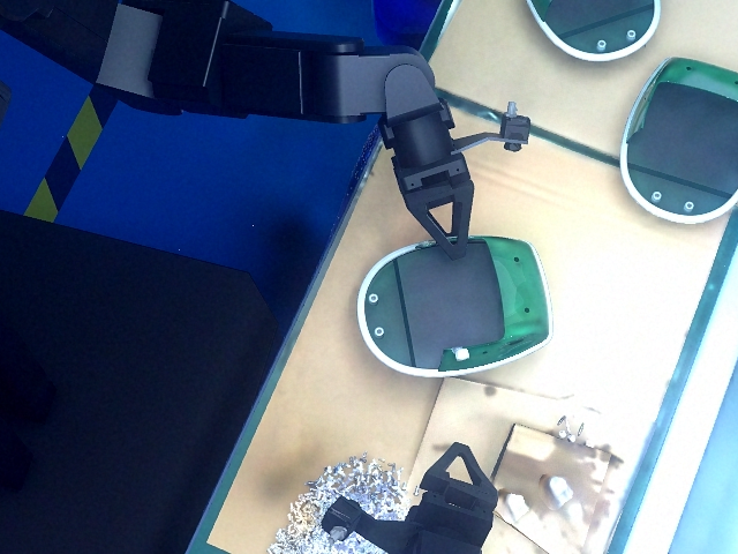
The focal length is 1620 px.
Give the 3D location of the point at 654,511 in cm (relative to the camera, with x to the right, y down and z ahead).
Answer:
(28.5, 23.4, 161.8)

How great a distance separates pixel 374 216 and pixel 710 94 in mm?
387

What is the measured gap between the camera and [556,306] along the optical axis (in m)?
1.698

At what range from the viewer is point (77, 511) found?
2.136 m

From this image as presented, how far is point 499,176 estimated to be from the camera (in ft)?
5.749

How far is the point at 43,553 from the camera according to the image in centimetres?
211.8

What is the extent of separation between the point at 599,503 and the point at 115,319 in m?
0.859

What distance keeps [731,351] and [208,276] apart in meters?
0.833

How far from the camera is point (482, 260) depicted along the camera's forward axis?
5.294 feet

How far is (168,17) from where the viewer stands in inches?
64.45

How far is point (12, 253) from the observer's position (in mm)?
2270

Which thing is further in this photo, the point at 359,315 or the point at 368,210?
the point at 368,210

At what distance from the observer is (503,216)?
1.735 metres

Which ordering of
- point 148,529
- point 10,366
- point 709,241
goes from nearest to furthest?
1. point 709,241
2. point 10,366
3. point 148,529

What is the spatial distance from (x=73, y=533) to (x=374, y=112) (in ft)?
2.828

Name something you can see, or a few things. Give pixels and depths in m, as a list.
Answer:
- green housing (424, 326): 1.589 m
- small brown board (559, 513): 1.610 m
- beige board (466, 416): 1.654 m

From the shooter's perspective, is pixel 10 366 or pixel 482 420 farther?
pixel 10 366

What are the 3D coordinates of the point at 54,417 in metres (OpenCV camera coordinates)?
(-0.422, 0.188, 2.183)
